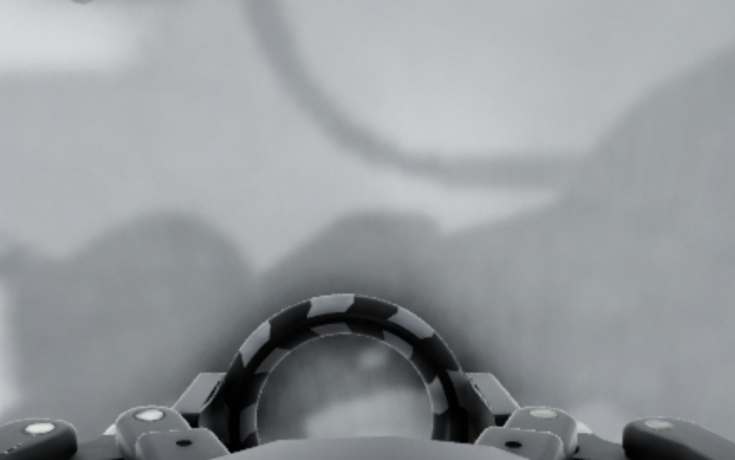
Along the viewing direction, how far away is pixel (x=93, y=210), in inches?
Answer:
Estimated at 7.2 in.
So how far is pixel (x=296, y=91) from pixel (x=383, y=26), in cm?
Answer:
2.7 cm
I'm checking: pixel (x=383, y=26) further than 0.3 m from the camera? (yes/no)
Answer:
No.
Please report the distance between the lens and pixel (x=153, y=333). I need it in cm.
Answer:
The depth is 18.3 cm.
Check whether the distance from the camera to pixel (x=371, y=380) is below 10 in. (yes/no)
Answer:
Yes.
